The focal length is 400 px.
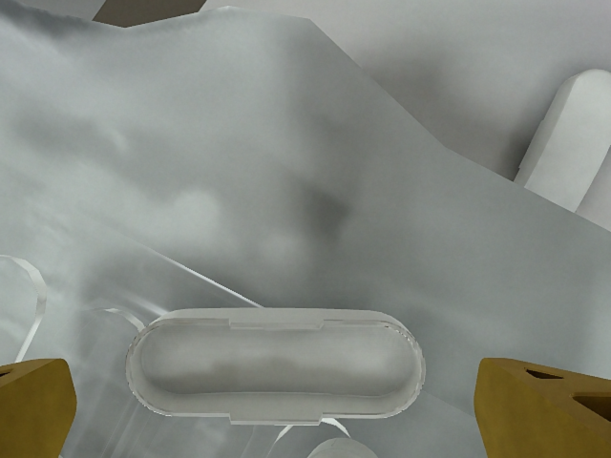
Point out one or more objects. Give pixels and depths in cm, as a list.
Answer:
- white shell [377,365]: 9.9 cm

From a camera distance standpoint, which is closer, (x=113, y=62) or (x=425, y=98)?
(x=113, y=62)

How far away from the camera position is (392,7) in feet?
0.529

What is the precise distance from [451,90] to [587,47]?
0.057 m

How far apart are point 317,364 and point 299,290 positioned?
2.1cm

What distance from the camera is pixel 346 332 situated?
9.9 cm

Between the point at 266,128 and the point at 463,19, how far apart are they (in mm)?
107

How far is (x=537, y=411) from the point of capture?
0.062 metres

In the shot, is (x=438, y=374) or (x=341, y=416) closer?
(x=341, y=416)

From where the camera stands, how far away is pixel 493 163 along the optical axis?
165 mm

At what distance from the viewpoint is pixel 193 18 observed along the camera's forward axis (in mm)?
108

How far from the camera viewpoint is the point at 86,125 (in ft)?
0.359

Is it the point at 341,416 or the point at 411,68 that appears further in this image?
the point at 411,68

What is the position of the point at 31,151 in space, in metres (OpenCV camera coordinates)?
(-0.075, -0.021, 0.110)

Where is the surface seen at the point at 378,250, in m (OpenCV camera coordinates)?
(0.020, 0.006, 0.112)

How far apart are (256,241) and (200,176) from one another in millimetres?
24

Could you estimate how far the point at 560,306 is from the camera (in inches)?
4.38

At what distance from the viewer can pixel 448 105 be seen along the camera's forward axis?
0.164m
